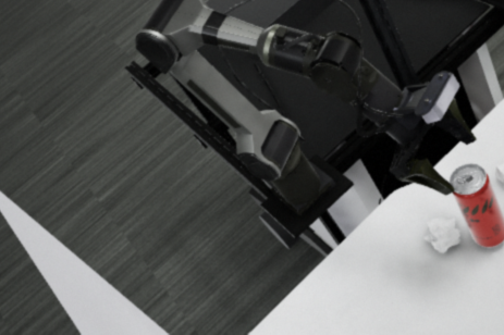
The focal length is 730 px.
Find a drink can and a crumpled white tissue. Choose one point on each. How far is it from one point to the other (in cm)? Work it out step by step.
Drink can: at (481, 213), depth ≈ 105.6 cm
Crumpled white tissue: at (440, 233), depth ≈ 115.4 cm
Gap across the image ≈ 6.1 cm
Depth gap = 115.4 − 105.6 = 9.8 cm
Total distance = √(gap across the image² + depth gap²) = √(6.1² + 9.8²) = 11.5 cm
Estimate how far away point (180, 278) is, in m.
2.370
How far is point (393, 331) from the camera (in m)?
1.099
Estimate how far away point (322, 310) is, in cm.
117.2
